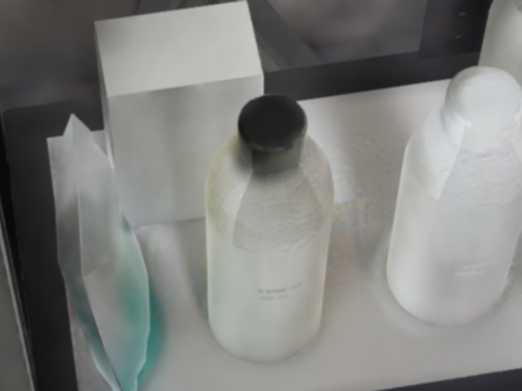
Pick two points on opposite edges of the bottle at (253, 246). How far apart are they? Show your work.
True size: about 7.9 cm
Opposite edges: (206, 245), (327, 250)
Apparent size = sqrt((327 - 206)^2 + (250 - 245)^2) = 121 px
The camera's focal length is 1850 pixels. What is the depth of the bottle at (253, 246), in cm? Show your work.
Distance = focal length * true size / apparent size = 1850 * 7.9 / 121 = 120.8 cm
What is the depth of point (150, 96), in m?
1.231
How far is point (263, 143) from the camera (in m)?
1.094
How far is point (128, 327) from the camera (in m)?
1.214
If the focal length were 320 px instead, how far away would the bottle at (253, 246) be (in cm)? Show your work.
Distance = focal length * true size / apparent size = 320 * 7.9 / 121 = 20.9 cm
